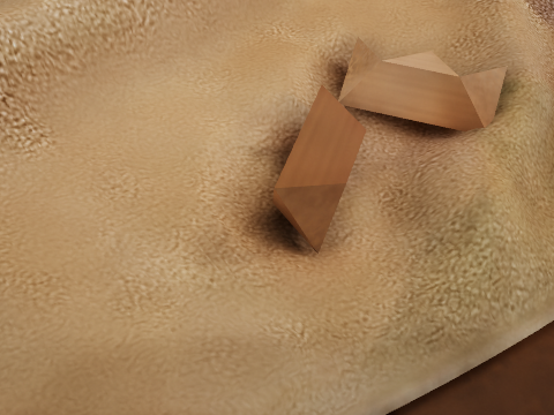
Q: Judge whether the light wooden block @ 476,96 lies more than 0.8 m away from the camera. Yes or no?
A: No.
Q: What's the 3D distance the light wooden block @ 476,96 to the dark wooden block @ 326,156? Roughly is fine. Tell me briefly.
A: About 0.07 m, straight-line.
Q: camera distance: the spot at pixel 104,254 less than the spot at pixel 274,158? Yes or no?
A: Yes.
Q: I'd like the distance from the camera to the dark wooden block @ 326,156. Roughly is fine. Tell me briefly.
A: The camera is 0.34 m from the dark wooden block @ 326,156.
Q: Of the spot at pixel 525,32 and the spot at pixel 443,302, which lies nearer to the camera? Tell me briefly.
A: The spot at pixel 443,302 sits closer.
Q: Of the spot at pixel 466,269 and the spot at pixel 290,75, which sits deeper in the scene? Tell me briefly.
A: That's the spot at pixel 290,75.
